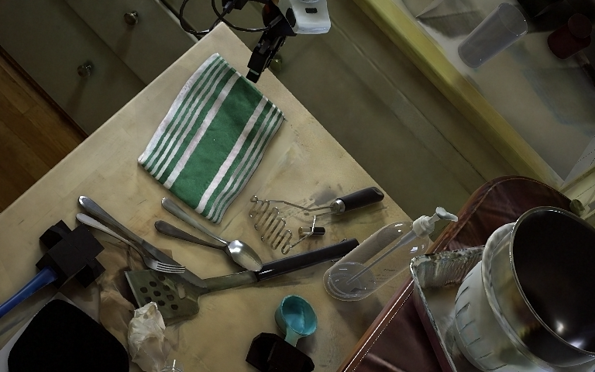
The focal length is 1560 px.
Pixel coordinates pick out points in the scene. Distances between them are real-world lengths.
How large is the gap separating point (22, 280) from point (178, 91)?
51.9cm

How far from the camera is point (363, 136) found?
3286 millimetres

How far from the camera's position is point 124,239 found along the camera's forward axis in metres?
2.41

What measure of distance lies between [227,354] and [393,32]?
928 mm

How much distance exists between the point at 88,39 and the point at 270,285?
115.3 centimetres

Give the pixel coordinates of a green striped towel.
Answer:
(217, 164)

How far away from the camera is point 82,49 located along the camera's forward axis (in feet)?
11.59

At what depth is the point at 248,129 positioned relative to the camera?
269.3 centimetres

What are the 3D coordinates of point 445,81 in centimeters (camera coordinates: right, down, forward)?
(29.6, -20.8, 310.7)

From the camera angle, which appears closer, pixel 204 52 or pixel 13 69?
pixel 204 52

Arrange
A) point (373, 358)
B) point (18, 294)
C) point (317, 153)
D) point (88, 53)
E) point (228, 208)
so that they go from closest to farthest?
point (18, 294) < point (373, 358) < point (228, 208) < point (317, 153) < point (88, 53)

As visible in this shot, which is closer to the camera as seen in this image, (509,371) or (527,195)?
(509,371)

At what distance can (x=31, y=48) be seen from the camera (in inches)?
141.93

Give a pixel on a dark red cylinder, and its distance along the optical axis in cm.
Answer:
(557, 40), 335.6 cm

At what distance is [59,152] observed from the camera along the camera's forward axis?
3.61 m

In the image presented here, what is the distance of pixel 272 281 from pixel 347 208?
9.10 inches

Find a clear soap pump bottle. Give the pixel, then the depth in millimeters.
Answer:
(352,285), 2581 millimeters

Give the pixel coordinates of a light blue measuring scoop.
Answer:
(295, 327)

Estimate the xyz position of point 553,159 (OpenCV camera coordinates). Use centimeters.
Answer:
(52.4, -5.5, 319.0)

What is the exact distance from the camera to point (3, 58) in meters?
3.65

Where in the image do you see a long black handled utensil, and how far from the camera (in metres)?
(283, 266), 2.560 metres

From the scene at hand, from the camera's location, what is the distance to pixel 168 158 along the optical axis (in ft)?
8.38
